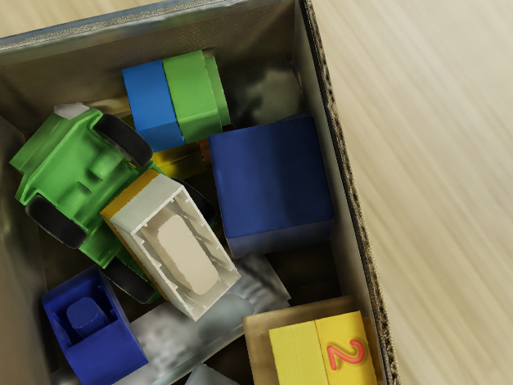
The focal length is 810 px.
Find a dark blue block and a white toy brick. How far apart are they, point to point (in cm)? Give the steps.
Dark blue block: pixel (262, 189), depth ≈ 37.3 cm
White toy brick: pixel (146, 210), depth ≈ 35.1 cm
Gap across the image ≈ 5.2 cm
Depth gap = 37.3 - 35.1 = 2.2 cm
Distance = sqrt(gap across the image^2 + depth gap^2) = sqrt(5.2^2 + 2.2^2) = 5.6 cm
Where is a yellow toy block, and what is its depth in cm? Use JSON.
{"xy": [308, 349], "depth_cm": 32.4}
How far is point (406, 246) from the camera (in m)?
0.423
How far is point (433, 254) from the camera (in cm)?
42.2
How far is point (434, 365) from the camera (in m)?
0.410
